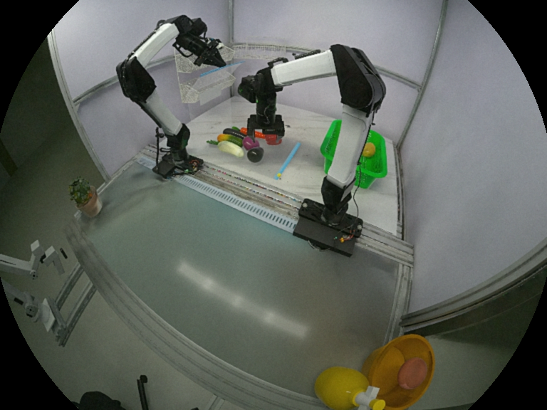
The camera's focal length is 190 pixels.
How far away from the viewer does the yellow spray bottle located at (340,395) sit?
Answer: 8.2 in.
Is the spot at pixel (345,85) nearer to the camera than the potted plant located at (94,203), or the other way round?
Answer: The spot at pixel (345,85).
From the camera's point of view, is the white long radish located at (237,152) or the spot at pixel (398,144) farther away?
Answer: The spot at pixel (398,144).
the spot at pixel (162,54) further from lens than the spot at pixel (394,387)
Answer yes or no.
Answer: Yes.
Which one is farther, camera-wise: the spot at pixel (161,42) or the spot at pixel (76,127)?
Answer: The spot at pixel (76,127).
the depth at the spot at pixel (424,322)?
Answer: 11.8 in.
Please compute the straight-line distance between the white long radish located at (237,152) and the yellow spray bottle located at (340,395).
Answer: 30.6 in.
